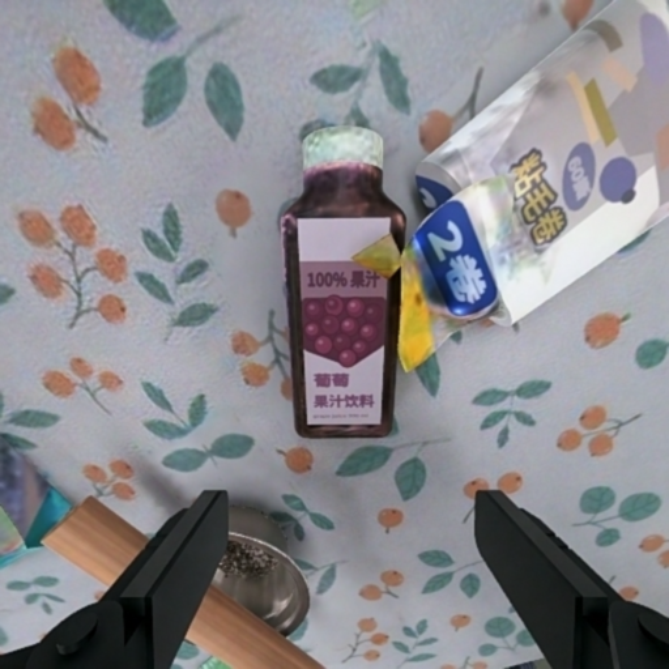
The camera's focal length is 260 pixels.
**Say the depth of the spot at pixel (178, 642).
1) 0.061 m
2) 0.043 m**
1)

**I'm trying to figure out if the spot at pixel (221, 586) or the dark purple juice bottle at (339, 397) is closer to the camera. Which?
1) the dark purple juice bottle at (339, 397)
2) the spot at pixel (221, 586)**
1)

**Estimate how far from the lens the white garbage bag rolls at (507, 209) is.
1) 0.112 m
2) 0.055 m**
1)

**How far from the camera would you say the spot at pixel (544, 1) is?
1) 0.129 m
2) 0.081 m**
1)

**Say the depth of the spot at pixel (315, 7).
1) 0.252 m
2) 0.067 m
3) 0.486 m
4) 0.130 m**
4)

